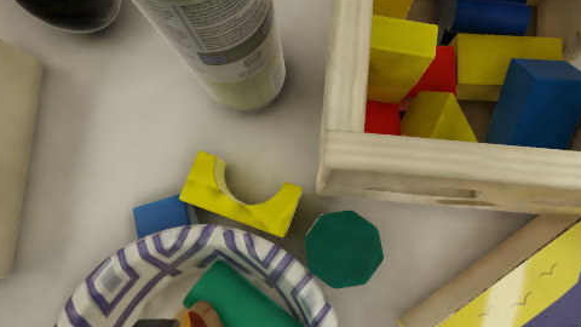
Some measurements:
Less than 9 centimetres between the lens and pixel (145, 241)? -> no
Less than 9 centimetres between the lens and the yellow arch block at (275, 212)? -> no
Less than 10 centimetres between the lens and the blue block at (479, 10)? -> no
